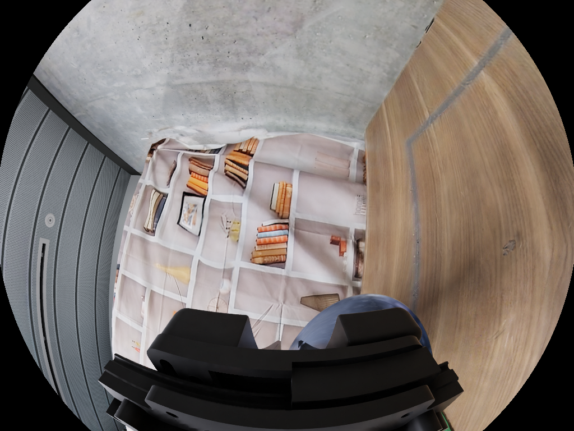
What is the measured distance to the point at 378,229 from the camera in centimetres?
52.1

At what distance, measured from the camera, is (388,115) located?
49.5 cm

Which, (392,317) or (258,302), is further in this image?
(258,302)

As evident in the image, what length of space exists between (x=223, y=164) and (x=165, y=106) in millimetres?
386

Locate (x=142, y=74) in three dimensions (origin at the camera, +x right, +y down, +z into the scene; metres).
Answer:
(-0.513, -0.499, 0.451)

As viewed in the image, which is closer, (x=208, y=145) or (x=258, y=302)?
(x=258, y=302)

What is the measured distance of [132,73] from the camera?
1.431 ft

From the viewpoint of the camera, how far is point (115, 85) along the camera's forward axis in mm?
462

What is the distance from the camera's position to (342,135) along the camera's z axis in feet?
2.50

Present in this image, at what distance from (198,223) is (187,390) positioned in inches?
24.23

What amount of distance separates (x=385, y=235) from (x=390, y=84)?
45.2cm

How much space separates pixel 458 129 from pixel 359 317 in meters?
0.38

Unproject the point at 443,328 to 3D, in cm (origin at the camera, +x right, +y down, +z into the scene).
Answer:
(24.6, 17.7, 21.2)

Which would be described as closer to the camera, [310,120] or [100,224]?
[310,120]

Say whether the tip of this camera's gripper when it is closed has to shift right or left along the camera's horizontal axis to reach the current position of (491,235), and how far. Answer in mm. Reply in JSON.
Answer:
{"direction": "right", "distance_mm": 268}

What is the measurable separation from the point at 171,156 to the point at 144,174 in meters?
0.14

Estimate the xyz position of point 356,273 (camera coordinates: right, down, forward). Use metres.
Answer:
(0.221, 0.185, 0.596)

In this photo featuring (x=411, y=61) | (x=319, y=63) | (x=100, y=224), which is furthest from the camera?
(x=100, y=224)

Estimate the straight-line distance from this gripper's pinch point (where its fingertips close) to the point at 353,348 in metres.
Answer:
0.12

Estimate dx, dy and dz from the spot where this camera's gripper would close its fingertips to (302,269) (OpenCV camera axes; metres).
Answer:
(0.046, 0.064, 0.464)

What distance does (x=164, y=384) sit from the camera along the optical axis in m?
0.03

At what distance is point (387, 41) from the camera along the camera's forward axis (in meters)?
0.33

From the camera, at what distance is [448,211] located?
0.857ft

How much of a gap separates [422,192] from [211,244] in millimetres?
577

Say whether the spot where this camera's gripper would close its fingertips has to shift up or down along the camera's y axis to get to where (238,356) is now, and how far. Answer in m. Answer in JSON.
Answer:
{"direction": "up", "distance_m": 0.073}

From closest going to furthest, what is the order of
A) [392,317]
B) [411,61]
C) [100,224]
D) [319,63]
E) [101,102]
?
[392,317]
[411,61]
[319,63]
[101,102]
[100,224]

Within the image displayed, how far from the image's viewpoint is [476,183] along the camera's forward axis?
0.650ft
